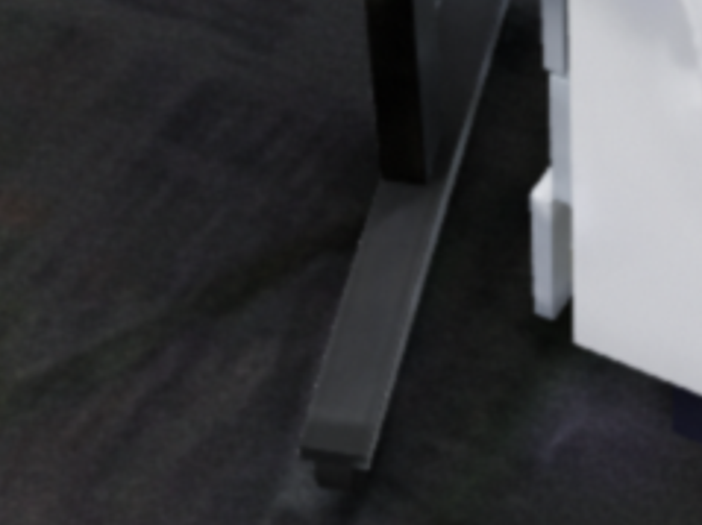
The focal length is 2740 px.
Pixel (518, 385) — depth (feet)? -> 7.8 feet, roughly.
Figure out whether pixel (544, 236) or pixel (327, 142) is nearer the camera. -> That would be pixel (544, 236).
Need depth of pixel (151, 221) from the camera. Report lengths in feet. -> Roughly 8.3 feet.
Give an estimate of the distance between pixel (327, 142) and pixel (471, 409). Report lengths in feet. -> They're about 1.1 feet apart.
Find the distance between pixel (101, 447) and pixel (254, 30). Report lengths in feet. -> Around 1.7 feet, point to point.
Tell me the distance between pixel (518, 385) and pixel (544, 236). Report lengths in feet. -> Close to 0.7 feet.
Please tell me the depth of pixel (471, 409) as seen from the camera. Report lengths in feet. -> Pixel (471, 409) sits about 7.7 feet away.
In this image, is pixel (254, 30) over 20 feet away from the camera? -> No.
